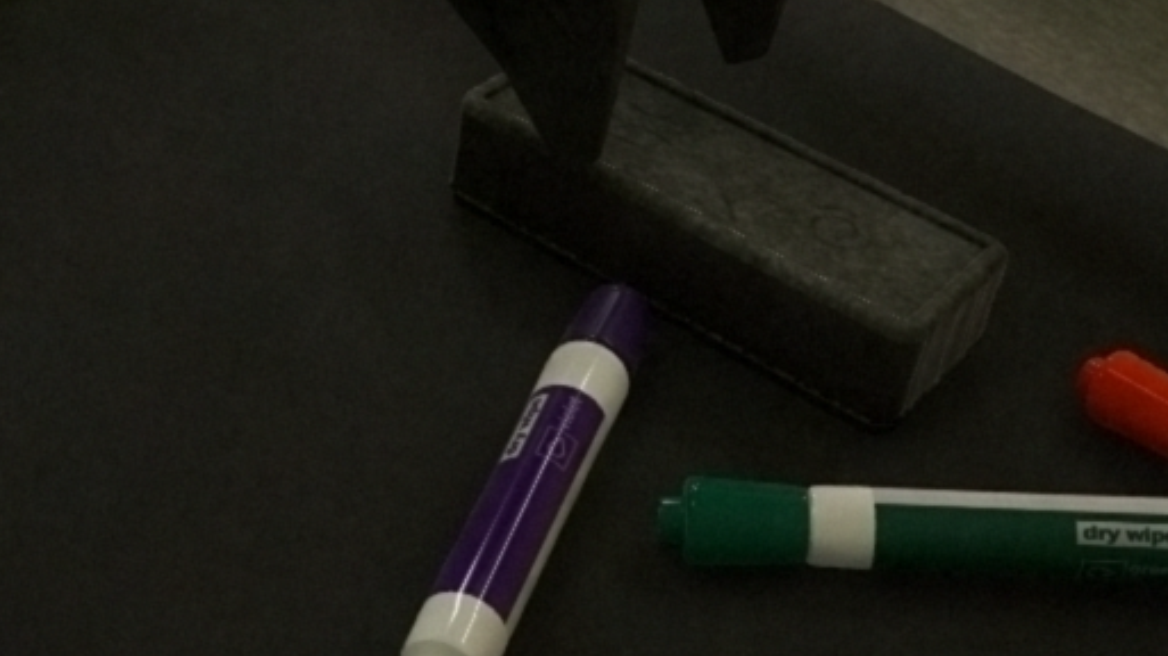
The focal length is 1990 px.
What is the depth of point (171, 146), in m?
0.493
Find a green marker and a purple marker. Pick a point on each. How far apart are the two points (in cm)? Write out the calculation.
Green marker: at (1055, 538), depth: about 38.8 cm
Purple marker: at (465, 584), depth: about 36.0 cm
Gap in the image plane: about 11.4 cm
Depth gap = 38.8 - 36.0 = 2.8 cm
Distance = sqrt(gap in the image plane^2 + depth gap^2) = sqrt(11.4^2 + 2.8^2) = 11.7 cm
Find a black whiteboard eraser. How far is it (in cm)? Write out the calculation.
Pixel: (868, 269)
Opposite edges: (462, 104), (969, 355)
Apparent span = sqrt((969 - 462)^2 + (355 - 104)^2) = 566 px
Real span: about 13.0 cm
Distance from the camera = focal length * real span / apparent span = 1990 * 13.0 / 566 = 45.7 cm
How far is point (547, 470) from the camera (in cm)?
38.9
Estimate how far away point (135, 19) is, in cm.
53.1
